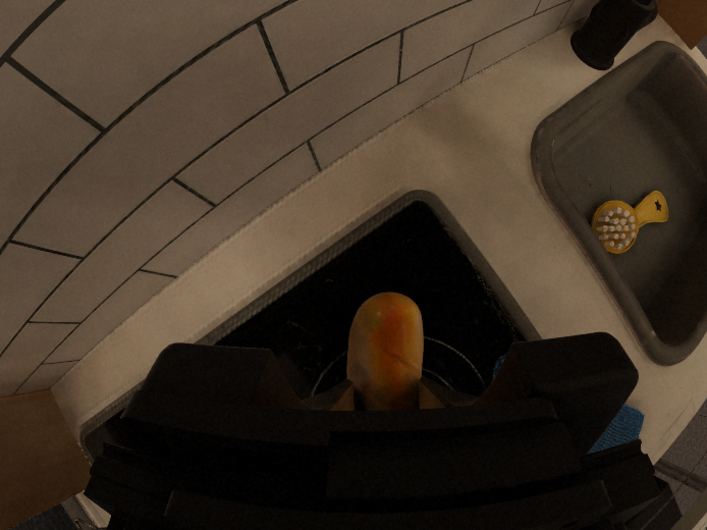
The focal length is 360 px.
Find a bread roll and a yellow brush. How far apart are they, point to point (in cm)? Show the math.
Bread roll: pixel (371, 356), depth: about 13.8 cm
Yellow brush: pixel (620, 221), depth: about 21.9 cm
Difference across the image: about 19.5 cm
Depth difference = 21.9 - 13.8 = 8.1 cm
Straight-line distance = sqrt(difference across the image^2 + depth difference^2) = sqrt(19.5^2 + 8.1^2) = 21.1 cm
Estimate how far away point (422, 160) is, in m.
0.18
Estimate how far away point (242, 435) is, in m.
0.04
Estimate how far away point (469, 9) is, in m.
0.13
